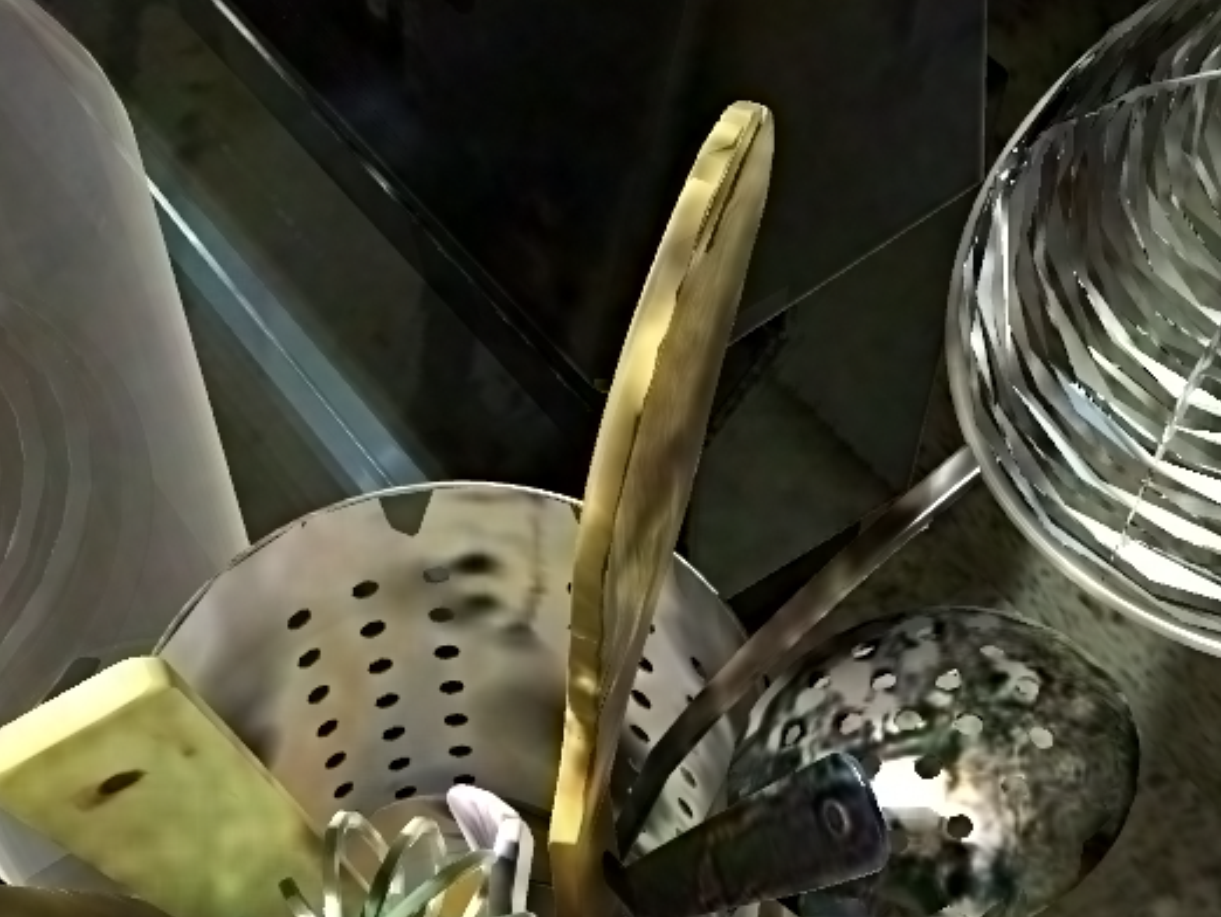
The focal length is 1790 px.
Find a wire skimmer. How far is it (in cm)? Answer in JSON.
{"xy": [1107, 87], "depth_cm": 27.5}
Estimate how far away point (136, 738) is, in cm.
20.7
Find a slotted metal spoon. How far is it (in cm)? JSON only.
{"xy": [1053, 824], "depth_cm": 27.7}
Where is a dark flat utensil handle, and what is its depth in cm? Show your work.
Position in the image: (759, 831)
Endpoints: (727, 808), (766, 900)
Span in the image = √((766 − 727)² + (900 − 808)²) = 100 px
Real span ≈ 1.6 cm
Depth = focal length × real span ÷ span in the image = 1790 × 1.6 ÷ 100 = 28.6 cm
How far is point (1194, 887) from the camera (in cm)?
48.4
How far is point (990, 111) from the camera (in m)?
0.380
